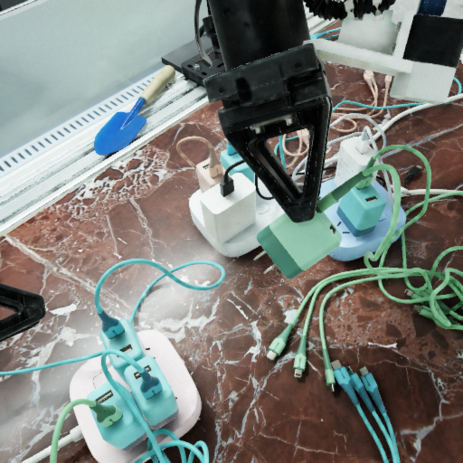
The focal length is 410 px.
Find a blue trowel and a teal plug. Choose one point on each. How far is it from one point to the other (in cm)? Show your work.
Blue trowel: at (124, 136), depth ≈ 61.4 cm
Teal plug: at (159, 397), depth ≈ 30.7 cm
Gap across the image ≈ 28.5 cm
Depth gap = 61.4 − 30.7 = 30.7 cm
Distance = √(gap across the image² + depth gap²) = √(28.5² + 30.7²) = 41.9 cm
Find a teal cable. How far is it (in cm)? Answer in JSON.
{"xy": [98, 289], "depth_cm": 29.8}
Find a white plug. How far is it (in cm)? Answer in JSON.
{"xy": [234, 192], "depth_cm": 41.7}
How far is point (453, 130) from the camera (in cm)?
58.2
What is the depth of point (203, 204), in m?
0.41
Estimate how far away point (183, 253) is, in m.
0.48
